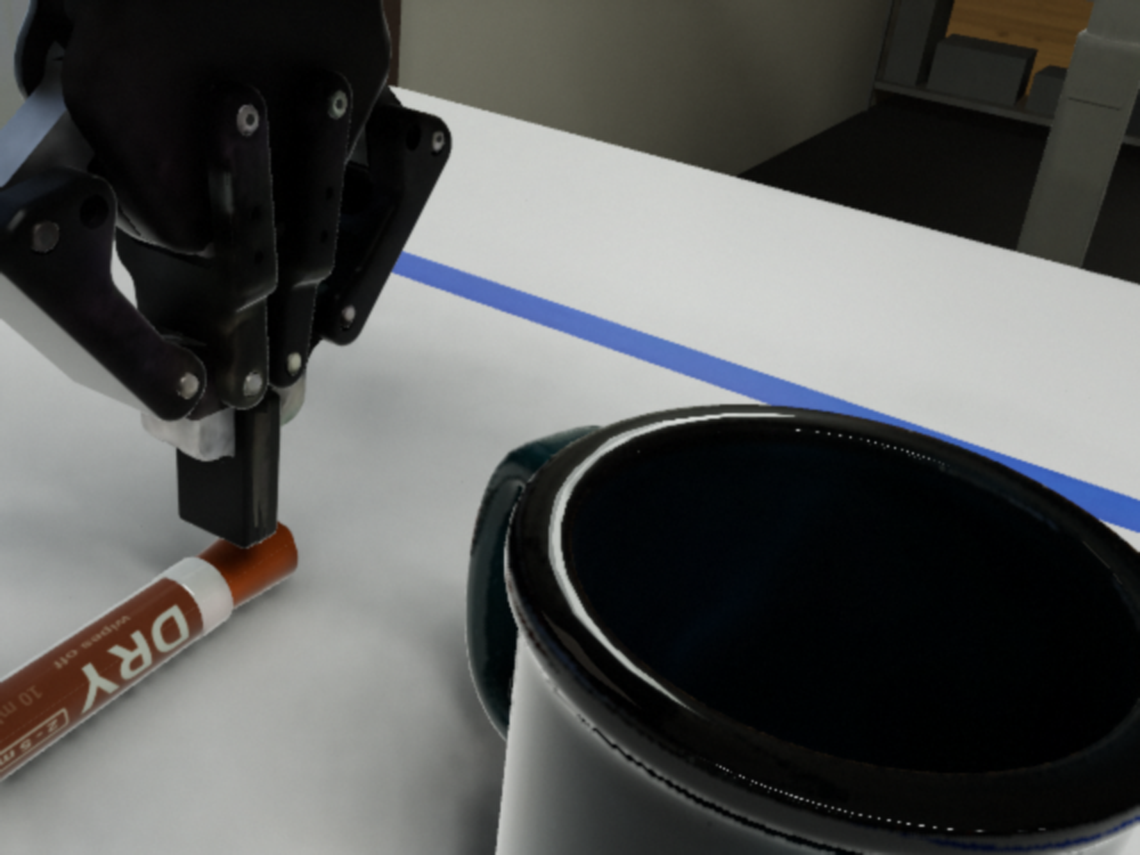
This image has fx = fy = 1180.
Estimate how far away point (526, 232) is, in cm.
56.5
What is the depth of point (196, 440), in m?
0.247
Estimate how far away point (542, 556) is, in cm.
17.1
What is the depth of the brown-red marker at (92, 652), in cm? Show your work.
Real size ≈ 1.7 cm
Endpoints: (76, 629), (121, 692)
Size in the image = √((121 - 76)² + (692 - 629)²) = 77 px
Depth = focal length · real size / size in the image = 1180 · 1.7 / 77 = 26.1 cm
